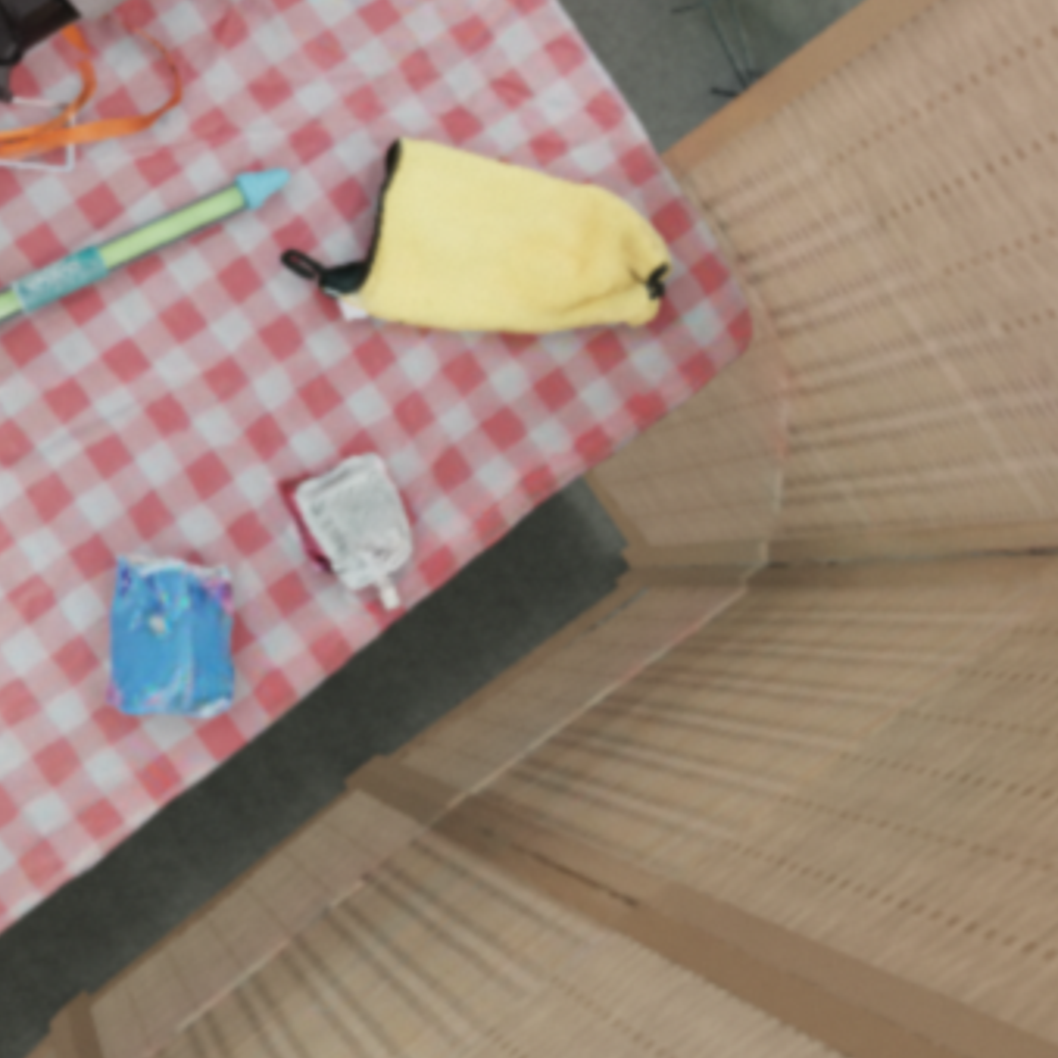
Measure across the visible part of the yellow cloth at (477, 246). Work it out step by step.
True span ~ 14.9 cm
Endpoints: (467, 330), (488, 159)
Apparent span = sqrt((488 - 467)**2 + (330 - 159)**2) = 172 px
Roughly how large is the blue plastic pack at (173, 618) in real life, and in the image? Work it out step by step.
True span ~ 12.8 cm
Endpoints: (167, 714), (178, 558)
Apparent span = sqrt((178 - 167)**2 + (714 - 558)**2) = 156 px
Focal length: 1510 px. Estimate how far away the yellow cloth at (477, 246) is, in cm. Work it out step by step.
Distance = focal length * true span / apparent span = 1510 * 14.9 / 172 = 130.8 cm
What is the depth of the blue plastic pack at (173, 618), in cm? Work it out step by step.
Distance = focal length * true span / apparent span = 1510 * 12.8 / 156 = 123.9 cm
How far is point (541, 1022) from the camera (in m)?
1.12
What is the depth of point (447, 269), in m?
1.32
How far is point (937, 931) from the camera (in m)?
0.91
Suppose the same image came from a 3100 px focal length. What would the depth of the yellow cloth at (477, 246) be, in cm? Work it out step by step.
Distance = focal length * true span / apparent span = 3100 * 14.9 / 172 = 268.5 cm
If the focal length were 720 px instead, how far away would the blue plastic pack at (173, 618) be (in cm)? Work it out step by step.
Distance = focal length * true span / apparent span = 720 * 12.8 / 156 = 59.1 cm
